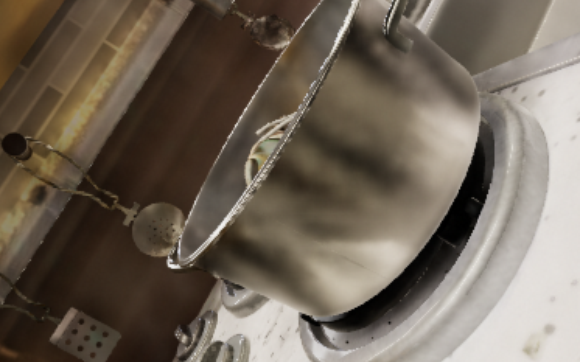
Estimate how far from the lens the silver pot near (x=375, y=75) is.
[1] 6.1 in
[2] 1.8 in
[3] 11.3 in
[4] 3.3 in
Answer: [1]
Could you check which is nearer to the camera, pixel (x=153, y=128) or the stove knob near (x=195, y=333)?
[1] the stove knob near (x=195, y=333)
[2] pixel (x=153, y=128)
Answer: [1]
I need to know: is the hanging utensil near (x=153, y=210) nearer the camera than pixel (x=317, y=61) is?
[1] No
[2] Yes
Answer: [1]
